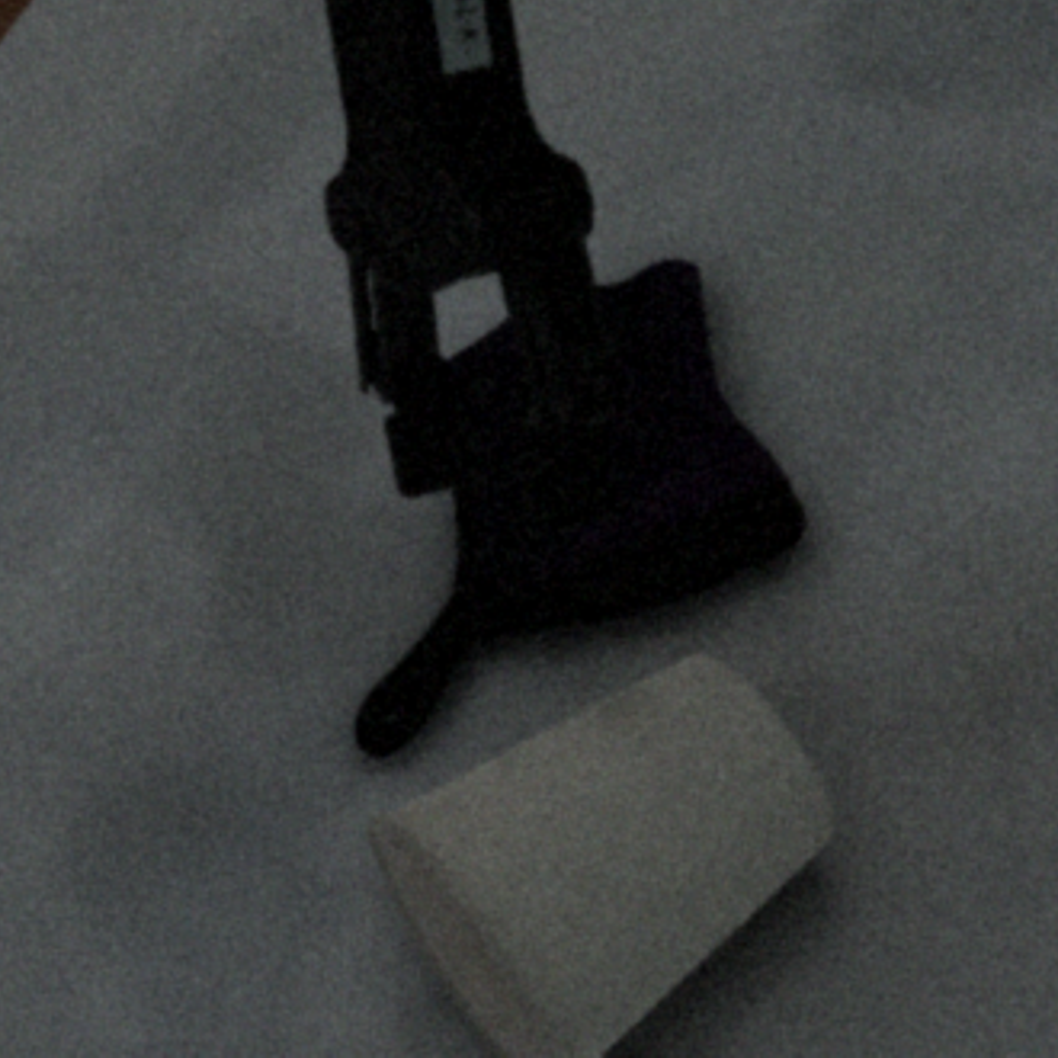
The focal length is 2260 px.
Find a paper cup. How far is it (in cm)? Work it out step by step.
Location: (485, 889)
Endpoints: (551, 728), (677, 983)
Size in the image = √((677 − 551)² + (983 − 728)²) = 284 px
Actual size ≈ 5.9 cm
Depth = focal length × actual size / size in the image = 2260 × 5.9 / 284 = 47.0 cm
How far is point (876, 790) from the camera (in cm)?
51.7
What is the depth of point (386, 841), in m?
0.51
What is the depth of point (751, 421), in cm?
62.1
